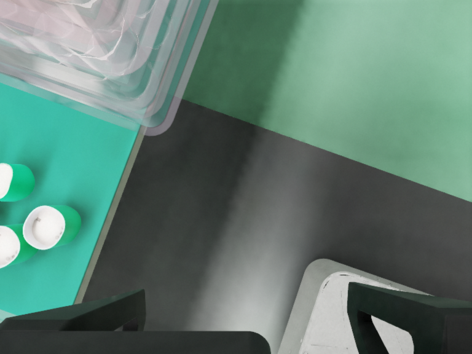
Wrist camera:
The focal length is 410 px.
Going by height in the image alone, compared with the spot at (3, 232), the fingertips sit lower.
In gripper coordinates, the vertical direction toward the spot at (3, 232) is down.
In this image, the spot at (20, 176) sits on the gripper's left.
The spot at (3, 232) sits 8.4in from the gripper's fingertips.
